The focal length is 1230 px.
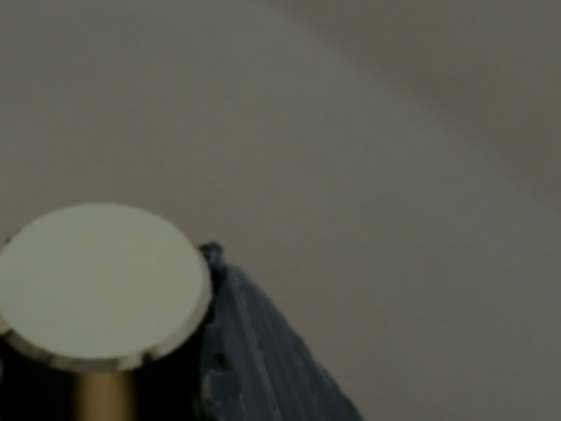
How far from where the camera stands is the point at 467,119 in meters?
0.225

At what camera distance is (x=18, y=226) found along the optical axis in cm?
19.7

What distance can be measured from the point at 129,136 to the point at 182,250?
13.3 centimetres

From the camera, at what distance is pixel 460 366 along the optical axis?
0.613ft

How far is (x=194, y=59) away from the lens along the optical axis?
229 mm

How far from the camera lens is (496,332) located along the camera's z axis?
19.2cm

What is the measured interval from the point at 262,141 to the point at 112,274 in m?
0.136

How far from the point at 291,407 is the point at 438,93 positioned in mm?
166

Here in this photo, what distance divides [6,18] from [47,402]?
0.165 m

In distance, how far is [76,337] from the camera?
7.7 cm

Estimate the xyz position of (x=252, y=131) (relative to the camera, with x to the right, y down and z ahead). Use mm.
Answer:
(-5, -14, 217)

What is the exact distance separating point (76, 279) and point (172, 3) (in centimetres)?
16.6

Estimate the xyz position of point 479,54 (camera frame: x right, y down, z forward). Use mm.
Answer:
(37, -29, 238)

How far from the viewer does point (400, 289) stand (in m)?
0.196

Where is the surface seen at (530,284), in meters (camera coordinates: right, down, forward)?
(0.039, 0.012, 0.200)

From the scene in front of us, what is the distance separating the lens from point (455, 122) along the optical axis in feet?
0.736

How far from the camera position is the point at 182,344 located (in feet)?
0.257
